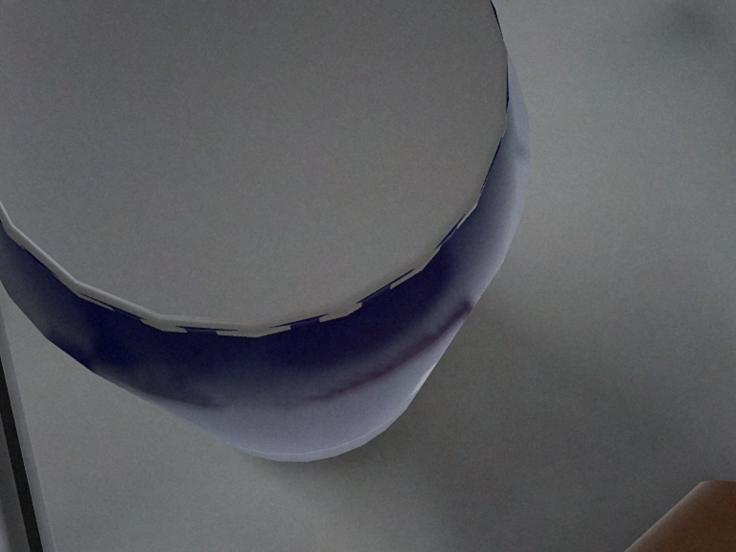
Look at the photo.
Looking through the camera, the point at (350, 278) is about 7.1 centimeters away.
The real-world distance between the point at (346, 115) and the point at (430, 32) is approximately 1.3 centimeters.
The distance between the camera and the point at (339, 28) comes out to 7.9 centimeters.
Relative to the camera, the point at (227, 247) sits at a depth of 7.2 centimeters.
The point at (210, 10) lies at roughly 7.9 centimeters from the camera.
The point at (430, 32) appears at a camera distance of 7.9 centimeters.
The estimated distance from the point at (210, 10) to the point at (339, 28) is 1.3 centimeters.
